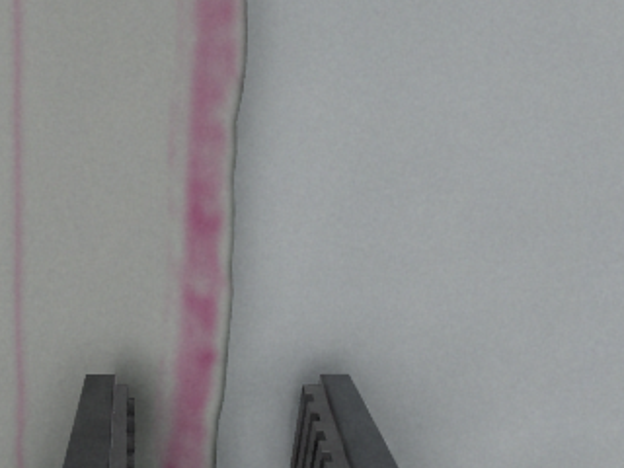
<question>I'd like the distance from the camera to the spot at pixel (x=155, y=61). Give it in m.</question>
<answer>0.128 metres.</answer>
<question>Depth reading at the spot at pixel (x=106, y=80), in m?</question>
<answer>0.127 metres.</answer>
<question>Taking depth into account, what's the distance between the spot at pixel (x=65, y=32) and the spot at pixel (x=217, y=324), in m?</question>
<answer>0.059 metres.</answer>
